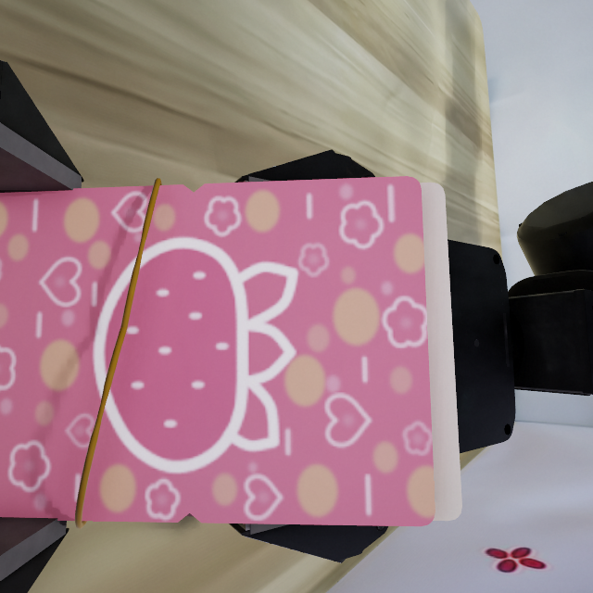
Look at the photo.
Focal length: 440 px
> Am I right that the surface at (50, 206) is closer to the camera than the thin brown-orange cord at pixel (83, 484), or not?
no
> Compute the depth difference, the surface at (565, 343) minus the surface at (234, 402). In meters, please.
0.052
> Give the depth of the surface at (337, 208) relative to the camera. In meters, please.
0.129
> For this image, determine the depth of the surface at (136, 308). In meters, please.
0.130
> Camera-to-surface at (247, 362) range (meters)?
0.126
> How far away does the surface at (213, 217) sit from the point where this was shot (meters)?
0.132
> The thin brown-orange cord at pixel (83, 484) is how far from the surface at (337, 208) (meters)?
0.101
